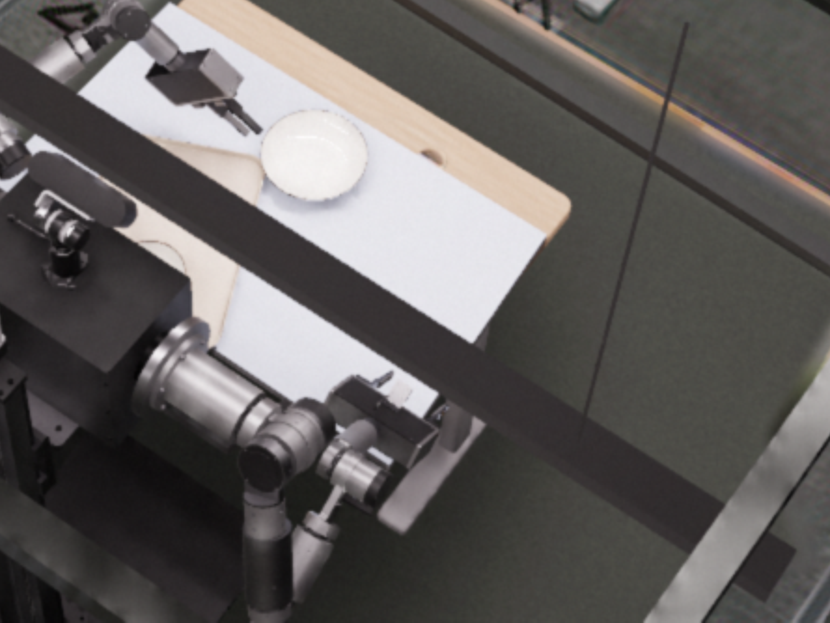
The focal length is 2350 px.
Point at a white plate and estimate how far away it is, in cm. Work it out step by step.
Position in the image: (297, 155)
Edges: (259, 155), (366, 155)
Apparent size = 366 − 259 = 107 px
True size ≈ 17.9 cm
Distance = focal length × true size / apparent size = 2350 × 17.9 / 107 = 393.1 cm
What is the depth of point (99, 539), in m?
3.886
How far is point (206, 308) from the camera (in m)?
3.770
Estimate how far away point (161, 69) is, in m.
3.837
